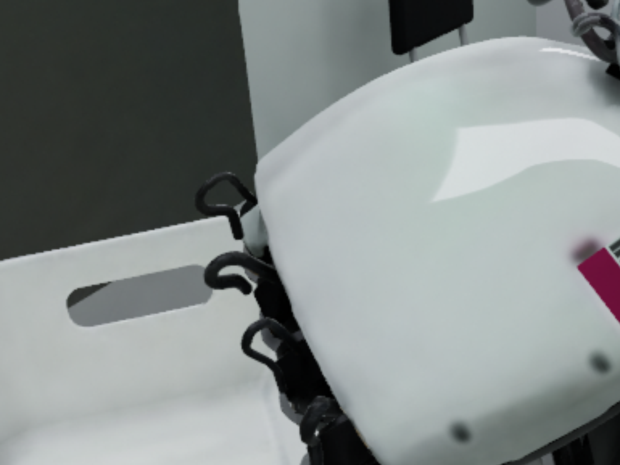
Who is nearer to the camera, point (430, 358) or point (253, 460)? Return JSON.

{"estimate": "point (430, 358)"}

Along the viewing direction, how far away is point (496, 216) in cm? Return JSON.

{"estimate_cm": 20.3}

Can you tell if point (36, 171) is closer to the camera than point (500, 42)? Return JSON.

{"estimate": false}

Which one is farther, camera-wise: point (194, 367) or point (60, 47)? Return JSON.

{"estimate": "point (60, 47)"}

